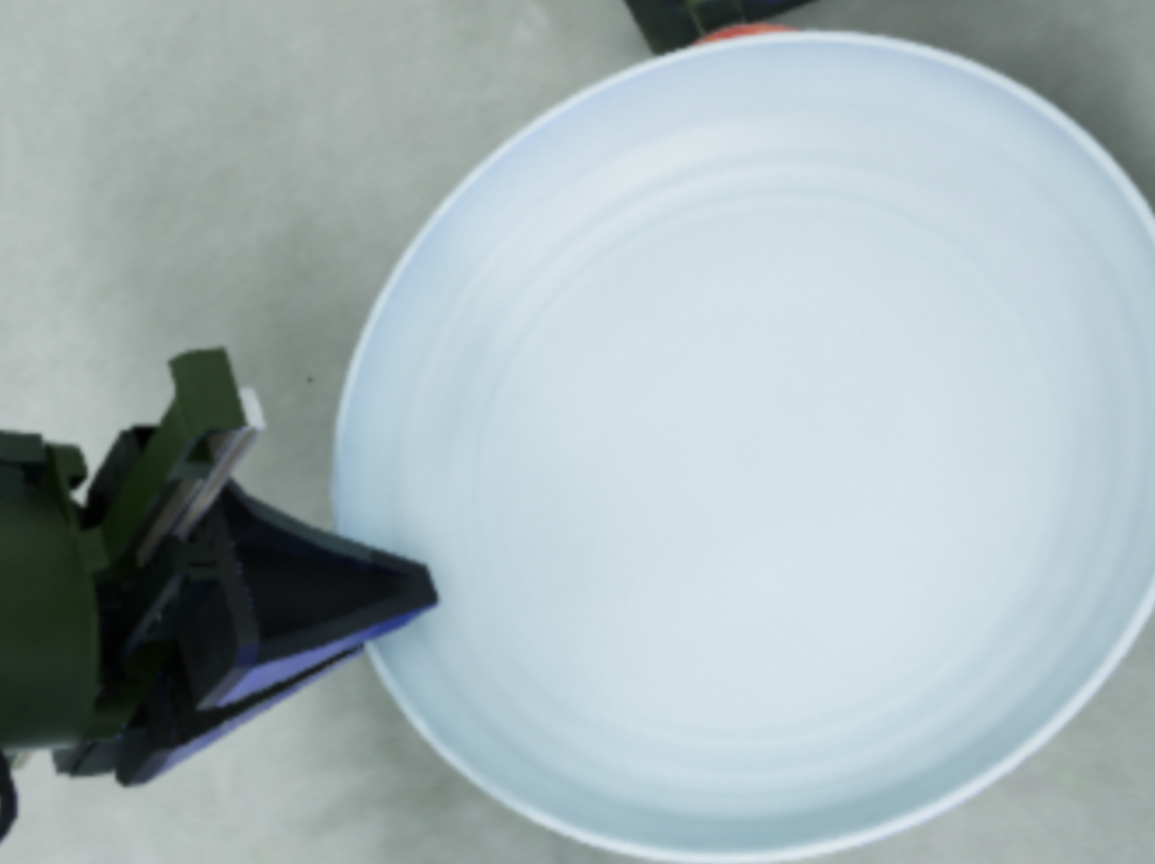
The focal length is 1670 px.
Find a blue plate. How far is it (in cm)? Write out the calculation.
Pixel: (698, 522)
Edge pixels: (664, 56), (877, 839)
Apparent size = sqrt((877 - 664)^2 + (839 - 56)^2) = 811 px
Real size: about 19.4 cm
Distance = focal length * real size / apparent size = 1670 * 19.4 / 811 = 39.9 cm
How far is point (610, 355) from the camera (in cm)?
41.8
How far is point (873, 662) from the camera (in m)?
0.371
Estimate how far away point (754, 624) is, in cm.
38.5
